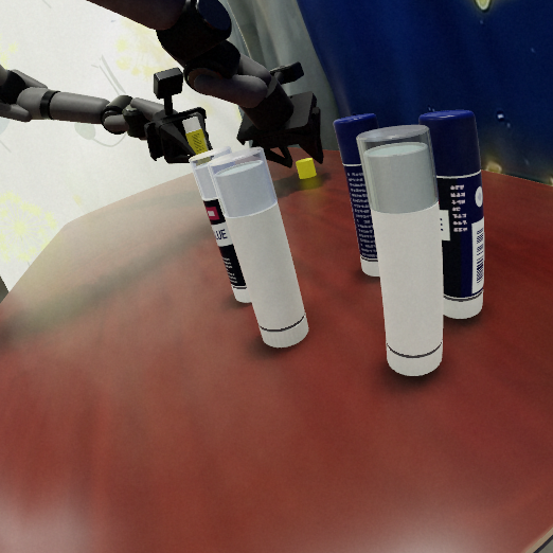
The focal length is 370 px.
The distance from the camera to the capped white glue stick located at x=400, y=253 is 12.1 cm.
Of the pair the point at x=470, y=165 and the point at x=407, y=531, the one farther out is the point at x=470, y=165.
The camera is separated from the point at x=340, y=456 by 11.9 cm.
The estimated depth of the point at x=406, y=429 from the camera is 12.2 cm.
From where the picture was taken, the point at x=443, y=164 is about 13.8 cm away.
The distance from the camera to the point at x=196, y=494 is 11.5 cm.
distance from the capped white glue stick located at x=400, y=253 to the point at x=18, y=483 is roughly 19.2 cm
